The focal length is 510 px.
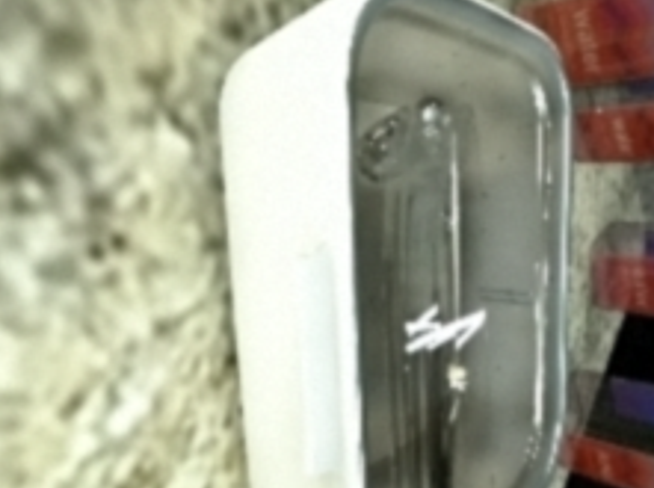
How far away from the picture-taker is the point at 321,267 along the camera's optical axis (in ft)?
0.381

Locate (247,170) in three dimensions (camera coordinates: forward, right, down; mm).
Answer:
(149, -17, -19)

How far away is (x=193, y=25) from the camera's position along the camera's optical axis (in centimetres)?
15.9

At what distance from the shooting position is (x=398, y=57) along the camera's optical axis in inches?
6.58

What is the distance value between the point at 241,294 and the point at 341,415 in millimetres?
54

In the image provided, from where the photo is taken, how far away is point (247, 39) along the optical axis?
6.67 inches

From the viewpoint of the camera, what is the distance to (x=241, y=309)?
162 mm

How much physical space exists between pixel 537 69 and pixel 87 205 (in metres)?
0.149

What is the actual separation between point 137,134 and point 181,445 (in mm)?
88

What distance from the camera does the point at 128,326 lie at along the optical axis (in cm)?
15.2

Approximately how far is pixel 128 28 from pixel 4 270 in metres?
0.065

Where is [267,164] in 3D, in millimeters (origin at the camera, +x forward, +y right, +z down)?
(138, -11, -19)

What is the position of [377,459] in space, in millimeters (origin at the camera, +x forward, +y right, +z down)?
(204, 24, 89)

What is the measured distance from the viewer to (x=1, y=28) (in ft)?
0.440

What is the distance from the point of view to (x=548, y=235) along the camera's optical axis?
19.4 centimetres

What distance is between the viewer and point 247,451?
0.561ft
